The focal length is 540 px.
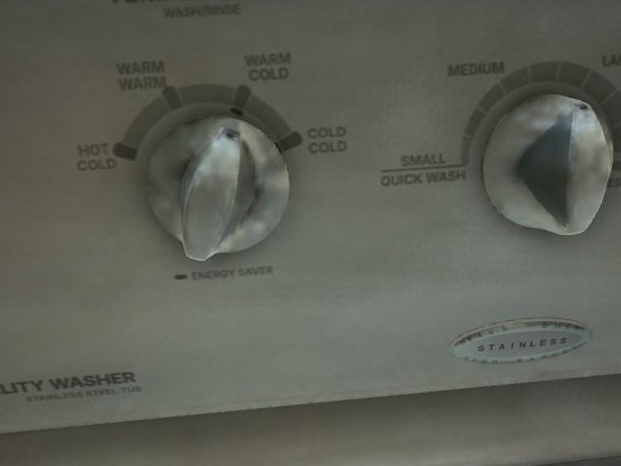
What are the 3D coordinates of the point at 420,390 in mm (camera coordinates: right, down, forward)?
(38, 55, 189)

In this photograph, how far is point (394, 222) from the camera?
16.1cm

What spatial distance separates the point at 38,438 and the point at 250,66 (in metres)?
0.15

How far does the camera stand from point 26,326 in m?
0.17

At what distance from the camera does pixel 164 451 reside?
197 mm

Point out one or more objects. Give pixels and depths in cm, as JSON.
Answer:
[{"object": "temperature knob", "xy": [239, 177], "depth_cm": 13.4}, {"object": "load size knob", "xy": [581, 152], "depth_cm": 13.4}]

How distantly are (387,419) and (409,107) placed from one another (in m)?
0.12

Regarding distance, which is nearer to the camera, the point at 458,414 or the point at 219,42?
the point at 219,42

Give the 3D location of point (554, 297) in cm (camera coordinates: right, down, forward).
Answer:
(7.9, 2.1, 17.5)

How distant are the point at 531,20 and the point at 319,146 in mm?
68

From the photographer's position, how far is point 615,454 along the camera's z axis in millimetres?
200

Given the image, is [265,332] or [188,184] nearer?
[188,184]

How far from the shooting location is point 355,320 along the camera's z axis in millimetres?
174

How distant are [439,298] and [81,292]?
0.361 feet

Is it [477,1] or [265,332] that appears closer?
[477,1]

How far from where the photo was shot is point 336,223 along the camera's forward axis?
0.16m

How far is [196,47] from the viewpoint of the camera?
146 mm

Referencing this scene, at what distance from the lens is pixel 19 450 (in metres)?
0.20
